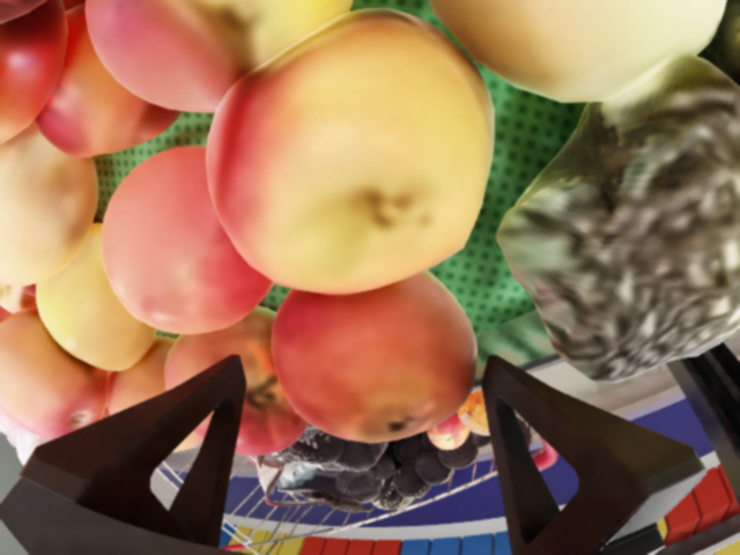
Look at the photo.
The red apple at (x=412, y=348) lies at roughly 9.7 centimeters from the camera.
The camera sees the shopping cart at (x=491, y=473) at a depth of 51.2 centimeters.
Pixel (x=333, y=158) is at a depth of 6.2 centimeters.
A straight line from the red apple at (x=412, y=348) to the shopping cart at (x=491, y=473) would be 55.5 centimeters long.
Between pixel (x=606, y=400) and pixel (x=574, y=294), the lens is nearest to pixel (x=574, y=294).
